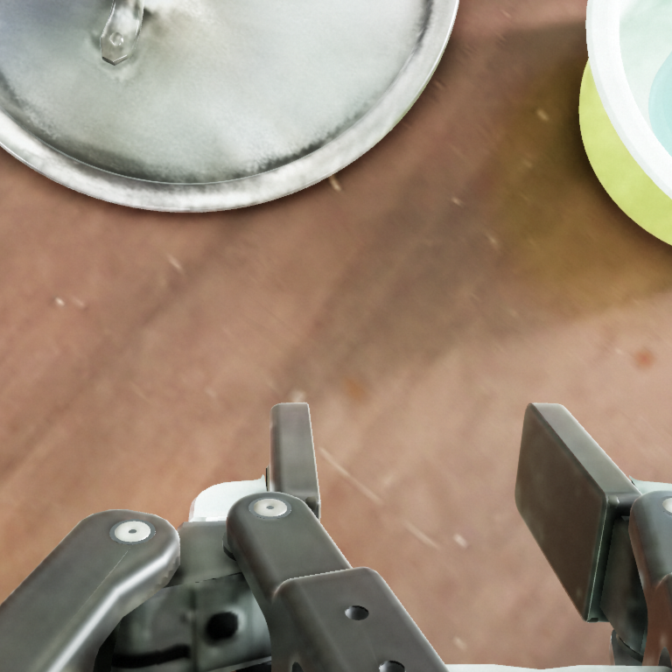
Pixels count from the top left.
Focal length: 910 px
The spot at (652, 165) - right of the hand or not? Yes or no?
Yes
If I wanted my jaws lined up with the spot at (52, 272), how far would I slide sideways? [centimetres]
The arm's lateral step to align the jaws with the spot at (52, 272) is 9.4cm left.
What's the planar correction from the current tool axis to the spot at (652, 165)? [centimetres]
To line the gripper up with the spot at (652, 165) in its own frame, it should move 8.0cm right and 3.8cm up.
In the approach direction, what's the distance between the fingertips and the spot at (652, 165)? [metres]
The remaining forward travel before the fingers are even with the spot at (652, 165) is 0.096m.
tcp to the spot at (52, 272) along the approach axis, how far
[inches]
Projected onto the approach axis, the distance from the fingertips to the spot at (52, 272) comes to 5.3in.
